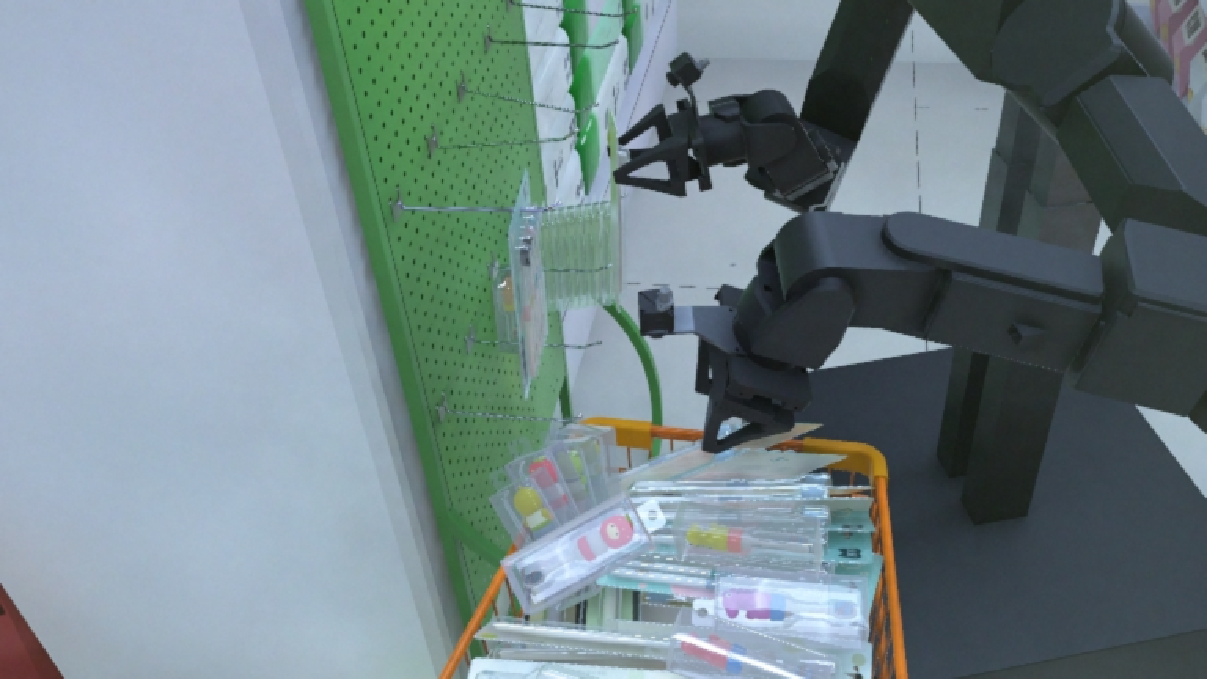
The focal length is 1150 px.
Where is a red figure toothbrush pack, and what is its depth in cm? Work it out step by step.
Position in the image: (610, 539)
Edge pixels: (514, 589), (658, 507)
Size in the image = √((658 - 514)² + (589 - 507)²) = 166 px
Real size ≈ 14.2 cm
Depth = focal length · real size / size in the image = 1150 · 14.2 / 166 = 98.4 cm
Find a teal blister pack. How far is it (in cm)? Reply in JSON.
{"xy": [535, 307], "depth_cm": 127.5}
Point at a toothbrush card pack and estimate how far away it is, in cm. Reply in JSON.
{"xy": [546, 635], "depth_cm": 96.0}
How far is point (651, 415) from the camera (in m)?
2.24
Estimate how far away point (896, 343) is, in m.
2.35
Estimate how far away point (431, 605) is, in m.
1.50
